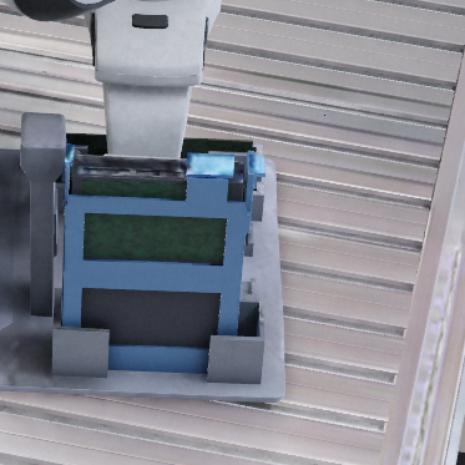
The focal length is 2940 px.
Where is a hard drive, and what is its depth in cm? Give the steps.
Position in the image: (166, 278)
Edge pixels: (63, 256), (242, 263)
Size in the image = √((242 - 63)² + (263 - 256)²) = 179 px
Actual size ≈ 10.3 cm
Depth = focal length · actual size / size in the image = 2940 · 10.3 / 179 = 169.2 cm
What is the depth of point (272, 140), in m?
1.924
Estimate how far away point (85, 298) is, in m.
1.719
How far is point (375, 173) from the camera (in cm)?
190.4
